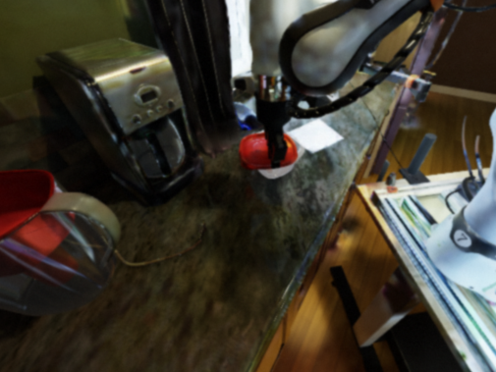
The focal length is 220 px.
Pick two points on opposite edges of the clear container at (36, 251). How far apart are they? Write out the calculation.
Physical span ≈ 25.9 cm
Opposite edges: (36, 169), (36, 316)
Apparent span = 316 − 169 = 147 px
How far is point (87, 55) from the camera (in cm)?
45.4
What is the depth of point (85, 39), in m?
0.55
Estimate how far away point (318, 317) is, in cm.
116.3
